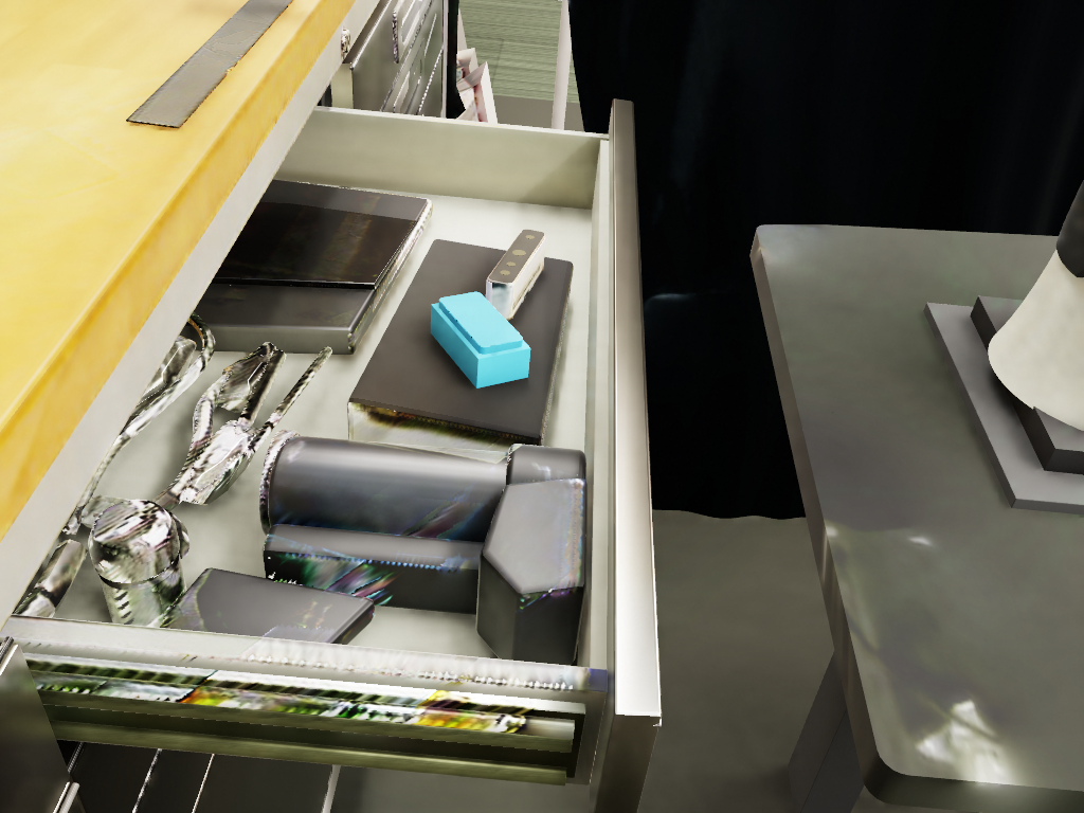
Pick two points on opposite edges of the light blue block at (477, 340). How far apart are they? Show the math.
Actual size ≈ 3.8 cm
Endpoints: (454, 361), (505, 318)
Apparent size = √((505 − 454)² + (361 − 318)²) = 67 px
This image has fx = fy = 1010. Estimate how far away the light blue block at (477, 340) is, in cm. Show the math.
Depth = focal length × actual size / apparent size = 1010 × 3.8 / 67 = 57.3 cm
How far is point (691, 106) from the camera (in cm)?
125.9
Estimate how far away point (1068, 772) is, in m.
0.469
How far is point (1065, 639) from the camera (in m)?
0.532
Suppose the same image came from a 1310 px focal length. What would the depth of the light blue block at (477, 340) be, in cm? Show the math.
Depth = focal length × actual size / apparent size = 1310 × 3.8 / 67 = 74.3 cm
